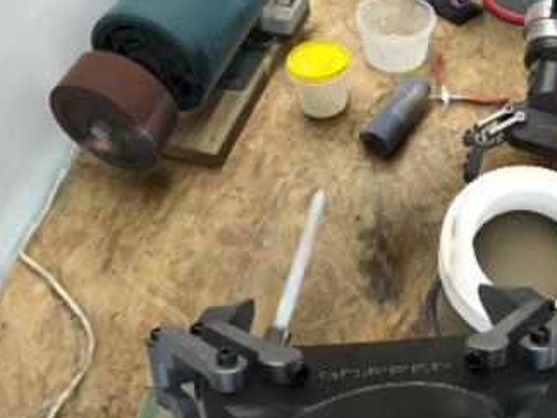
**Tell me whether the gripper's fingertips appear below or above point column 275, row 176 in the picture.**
below

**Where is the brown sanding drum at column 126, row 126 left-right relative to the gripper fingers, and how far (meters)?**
left: 0.234 m

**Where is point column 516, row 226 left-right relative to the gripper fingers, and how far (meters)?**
right: 0.106 m

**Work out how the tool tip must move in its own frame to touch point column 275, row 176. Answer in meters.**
left: 0.087 m, up: 0.024 m and forward: 0.371 m

